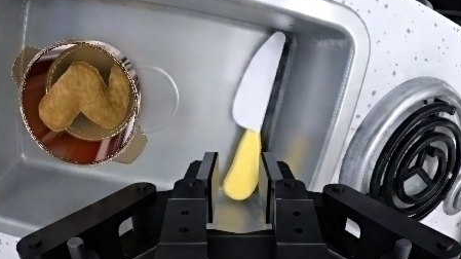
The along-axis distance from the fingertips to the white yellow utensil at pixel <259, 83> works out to 7.8 cm.
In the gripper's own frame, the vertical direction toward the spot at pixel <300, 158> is down.
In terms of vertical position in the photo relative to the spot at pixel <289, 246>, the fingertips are further up.
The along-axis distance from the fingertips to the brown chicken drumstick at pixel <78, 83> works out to 3.5 cm.
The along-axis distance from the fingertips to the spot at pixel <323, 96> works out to 3.9 cm.
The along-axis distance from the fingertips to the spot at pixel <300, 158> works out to 4.7 cm.
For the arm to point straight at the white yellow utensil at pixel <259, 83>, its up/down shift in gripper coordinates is 3.8 cm up.
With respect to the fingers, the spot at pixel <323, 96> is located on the right.
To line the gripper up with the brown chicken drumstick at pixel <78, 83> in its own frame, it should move 10.6 cm to the left and 4.4 cm up.
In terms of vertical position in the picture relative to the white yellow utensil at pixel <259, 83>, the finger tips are further down.
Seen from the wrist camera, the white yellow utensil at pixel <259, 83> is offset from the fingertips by 1.6 cm to the right.
